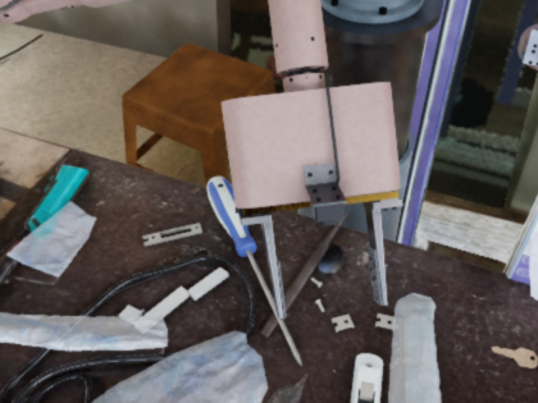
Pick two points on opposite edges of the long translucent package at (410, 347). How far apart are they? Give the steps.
Physical span ≈ 4.3 cm
Edge pixels: (391, 347), (436, 347)
Apparent span = 436 - 391 = 45 px
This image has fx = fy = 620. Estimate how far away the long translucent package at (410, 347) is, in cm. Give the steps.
Depth = focal length × physical span / apparent span = 620 × 4.3 / 45 = 59.2 cm
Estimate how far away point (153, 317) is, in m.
0.651
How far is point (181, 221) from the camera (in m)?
0.759
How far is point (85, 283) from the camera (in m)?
0.698
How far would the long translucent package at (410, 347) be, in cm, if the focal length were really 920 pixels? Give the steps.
Depth = focal length × physical span / apparent span = 920 × 4.3 / 45 = 87.9 cm
